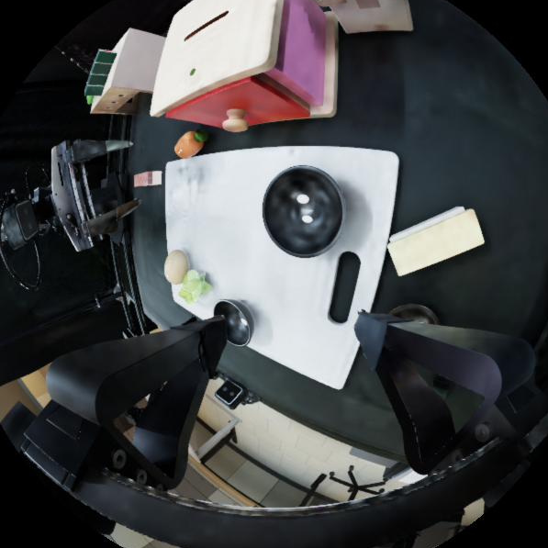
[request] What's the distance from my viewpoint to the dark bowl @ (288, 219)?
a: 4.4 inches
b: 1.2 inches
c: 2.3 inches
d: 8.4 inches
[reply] d
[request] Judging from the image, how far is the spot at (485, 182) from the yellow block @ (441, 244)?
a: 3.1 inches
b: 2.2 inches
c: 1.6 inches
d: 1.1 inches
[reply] a
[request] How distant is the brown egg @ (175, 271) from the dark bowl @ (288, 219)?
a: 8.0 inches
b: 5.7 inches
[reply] a
